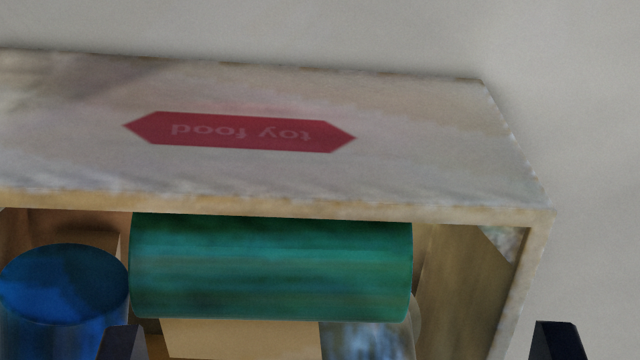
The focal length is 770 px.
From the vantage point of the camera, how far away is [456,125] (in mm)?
190

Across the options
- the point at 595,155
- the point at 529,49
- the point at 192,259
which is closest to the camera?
the point at 192,259

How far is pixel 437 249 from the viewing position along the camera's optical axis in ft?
0.765

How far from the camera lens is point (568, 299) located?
0.269 metres

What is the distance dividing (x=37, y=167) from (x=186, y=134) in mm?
33

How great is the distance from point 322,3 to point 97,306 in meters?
0.093

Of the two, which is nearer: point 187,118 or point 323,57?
point 187,118

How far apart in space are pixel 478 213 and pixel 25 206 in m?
0.093

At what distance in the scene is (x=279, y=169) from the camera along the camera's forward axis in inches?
6.48

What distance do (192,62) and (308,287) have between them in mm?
74

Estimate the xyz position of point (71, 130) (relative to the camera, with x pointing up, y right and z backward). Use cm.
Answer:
(1.1, -5.4, -16.8)

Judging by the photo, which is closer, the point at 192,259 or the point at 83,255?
the point at 192,259

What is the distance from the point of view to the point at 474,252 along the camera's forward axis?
20.1 cm

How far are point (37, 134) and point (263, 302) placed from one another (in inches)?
2.38

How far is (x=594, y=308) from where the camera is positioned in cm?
27.2

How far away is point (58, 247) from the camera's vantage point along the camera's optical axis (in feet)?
0.627

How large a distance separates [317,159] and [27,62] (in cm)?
7.9

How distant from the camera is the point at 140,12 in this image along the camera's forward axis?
19.5cm

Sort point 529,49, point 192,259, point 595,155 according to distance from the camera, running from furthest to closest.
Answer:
point 595,155
point 529,49
point 192,259

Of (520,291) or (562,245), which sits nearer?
(520,291)

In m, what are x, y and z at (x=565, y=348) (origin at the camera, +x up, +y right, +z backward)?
(-0.028, 0.040, -0.126)

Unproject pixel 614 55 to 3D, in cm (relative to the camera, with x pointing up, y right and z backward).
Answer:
(3.5, 8.3, -21.5)

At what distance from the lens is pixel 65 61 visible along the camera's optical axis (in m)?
0.194
